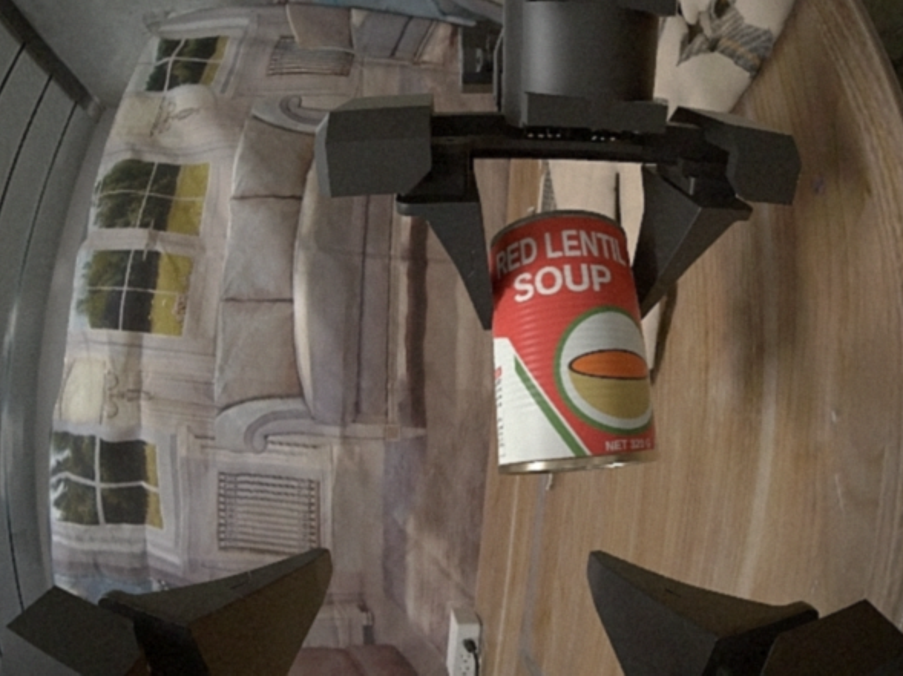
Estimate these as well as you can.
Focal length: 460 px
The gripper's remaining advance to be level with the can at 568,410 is 26 mm.
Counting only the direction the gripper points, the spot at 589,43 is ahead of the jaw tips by 5 mm.
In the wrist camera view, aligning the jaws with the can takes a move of 38 mm right and 46 mm up.
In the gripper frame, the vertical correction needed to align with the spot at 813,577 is 61 mm down.
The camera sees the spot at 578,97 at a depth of 131 mm.
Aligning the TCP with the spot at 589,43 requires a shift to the right.
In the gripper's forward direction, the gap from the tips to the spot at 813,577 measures 26 mm.
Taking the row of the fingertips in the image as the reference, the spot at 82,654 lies below it.
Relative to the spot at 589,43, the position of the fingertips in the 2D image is lower.
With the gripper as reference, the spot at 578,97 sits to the right.
